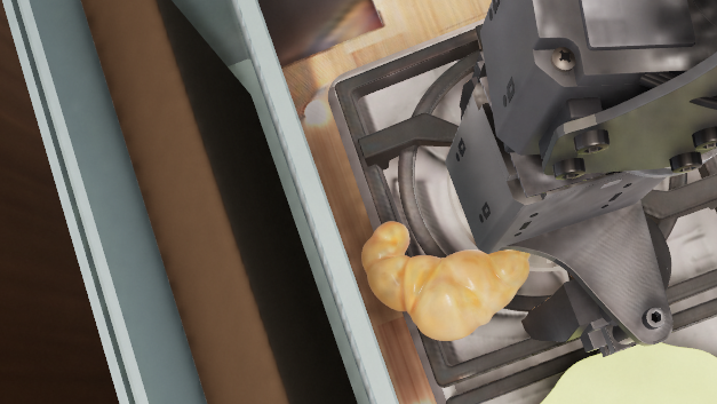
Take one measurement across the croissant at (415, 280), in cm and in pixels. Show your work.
Actual size: about 5.6 cm
Edge pixels: (363, 268), (508, 302)
Apparent size = sqrt((508 - 363)^2 + (302 - 268)^2) = 149 px
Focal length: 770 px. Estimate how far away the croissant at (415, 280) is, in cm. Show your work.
Depth = focal length * actual size / apparent size = 770 * 5.6 / 149 = 28.9 cm
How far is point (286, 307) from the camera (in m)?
0.225
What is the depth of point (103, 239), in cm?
17.0
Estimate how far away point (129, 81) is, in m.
0.204
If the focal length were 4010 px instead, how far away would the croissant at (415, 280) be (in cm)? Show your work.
Depth = focal length * actual size / apparent size = 4010 * 5.6 / 149 = 150.7 cm
